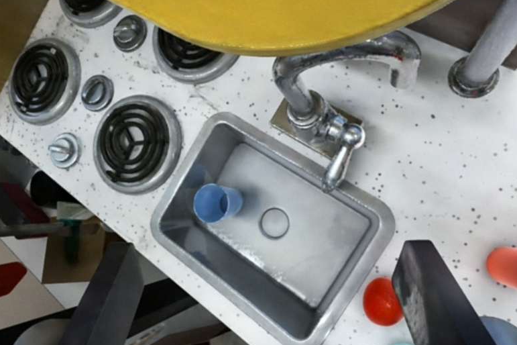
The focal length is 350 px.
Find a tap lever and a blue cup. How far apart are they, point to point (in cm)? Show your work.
Tap lever: at (348, 135), depth ~ 32.8 cm
Blue cup: at (214, 199), depth ~ 47.8 cm
Difference in the image plane ~ 15.8 cm
Depth difference = 47.8 - 32.8 = 15.0 cm
Total distance = sqrt(difference in the image plane**2 + depth difference**2) = sqrt(15.8**2 + 15.0**2) = 21.8 cm
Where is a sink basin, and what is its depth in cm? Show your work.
Pixel: (307, 288)
Edge pixels: (176, 171), (358, 289)
Apparent size = sqrt((358 - 176)**2 + (289 - 171)**2) = 217 px
Physical size ~ 25.1 cm
Depth = focal length * physical size / apparent size = 350 * 25.1 / 217 = 40.5 cm
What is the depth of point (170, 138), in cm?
43.9
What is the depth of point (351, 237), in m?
0.432
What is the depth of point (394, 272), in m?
0.118
